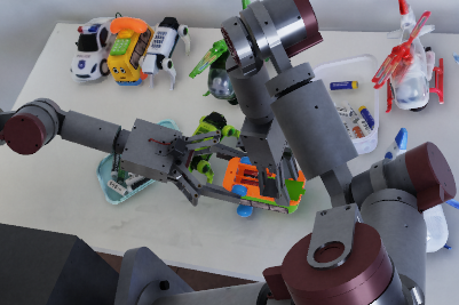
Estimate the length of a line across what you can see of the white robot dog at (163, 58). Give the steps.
Actual size ≈ 13.7 cm
Endpoints: (150, 87), (179, 24)
Apparent size = √((179 − 150)² + (87 − 24)²) = 69 px
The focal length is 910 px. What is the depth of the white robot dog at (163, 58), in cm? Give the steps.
Distance = focal length × actual size ÷ apparent size = 910 × 13.7 ÷ 69 = 180.7 cm
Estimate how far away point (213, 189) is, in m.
1.475
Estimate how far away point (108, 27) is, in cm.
186.2
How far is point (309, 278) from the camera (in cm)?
77.9
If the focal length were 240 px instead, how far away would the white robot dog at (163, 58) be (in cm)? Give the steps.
Distance = focal length × actual size ÷ apparent size = 240 × 13.7 ÷ 69 = 47.7 cm
